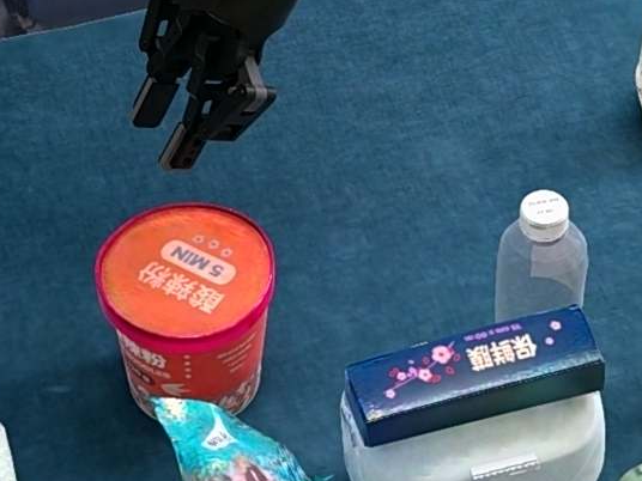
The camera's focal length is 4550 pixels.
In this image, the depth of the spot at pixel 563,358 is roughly 291 centimetres.
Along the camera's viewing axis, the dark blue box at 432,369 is 291 centimetres out.
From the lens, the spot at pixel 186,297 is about 300 centimetres away.
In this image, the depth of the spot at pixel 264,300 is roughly 300 centimetres.
